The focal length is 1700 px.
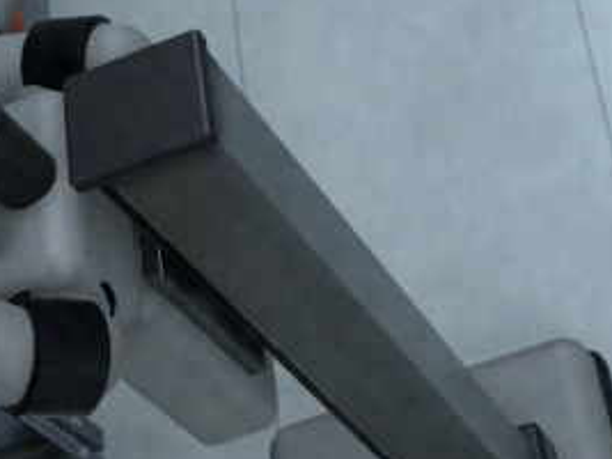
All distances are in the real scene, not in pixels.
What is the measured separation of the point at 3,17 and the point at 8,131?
0.30m

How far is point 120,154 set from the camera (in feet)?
4.41

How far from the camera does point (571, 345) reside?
2.27m

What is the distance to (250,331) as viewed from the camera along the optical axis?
161.2cm

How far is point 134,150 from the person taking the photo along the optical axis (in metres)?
1.34

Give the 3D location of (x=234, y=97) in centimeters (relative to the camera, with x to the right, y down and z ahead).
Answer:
(-5.9, -11.0, 142.1)

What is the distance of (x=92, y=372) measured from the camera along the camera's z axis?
4.417 ft

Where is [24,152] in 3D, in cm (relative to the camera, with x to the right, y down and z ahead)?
(-22.8, -6.2, 137.7)

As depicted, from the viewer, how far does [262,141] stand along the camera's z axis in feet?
4.77

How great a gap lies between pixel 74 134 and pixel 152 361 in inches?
10.44

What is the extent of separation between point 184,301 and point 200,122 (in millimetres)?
241

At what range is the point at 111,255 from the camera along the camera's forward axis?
56.60 inches

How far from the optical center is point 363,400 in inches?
68.67

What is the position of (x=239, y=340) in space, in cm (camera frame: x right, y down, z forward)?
(-6.2, 10.4, 159.8)

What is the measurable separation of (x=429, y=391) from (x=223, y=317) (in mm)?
279

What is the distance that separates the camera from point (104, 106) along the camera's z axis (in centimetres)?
137.4

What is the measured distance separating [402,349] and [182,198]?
373 mm
